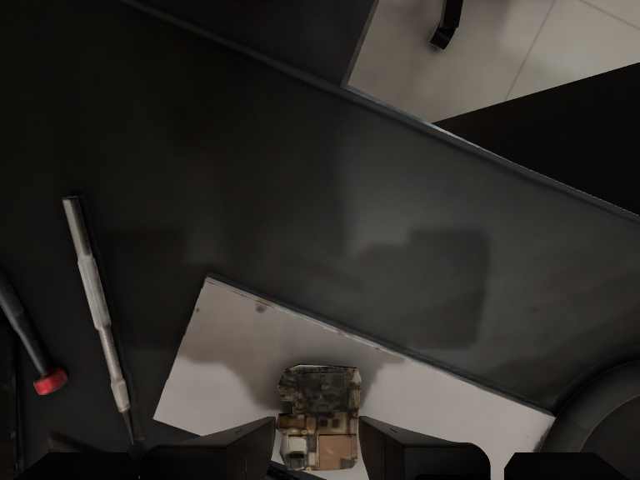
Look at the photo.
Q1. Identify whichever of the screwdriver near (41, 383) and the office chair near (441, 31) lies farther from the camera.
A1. office chair

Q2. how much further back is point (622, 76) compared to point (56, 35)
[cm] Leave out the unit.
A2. 11.4

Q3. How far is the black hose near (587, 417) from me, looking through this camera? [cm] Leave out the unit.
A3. 18.2

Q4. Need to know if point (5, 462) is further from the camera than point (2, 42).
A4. Yes

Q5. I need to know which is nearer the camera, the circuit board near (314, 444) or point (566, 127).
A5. circuit board near (314, 444)

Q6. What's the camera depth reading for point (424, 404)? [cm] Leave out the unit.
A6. 19.0

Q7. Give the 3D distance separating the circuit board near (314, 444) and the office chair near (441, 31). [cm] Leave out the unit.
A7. 86.6

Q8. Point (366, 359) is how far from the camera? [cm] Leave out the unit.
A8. 18.3

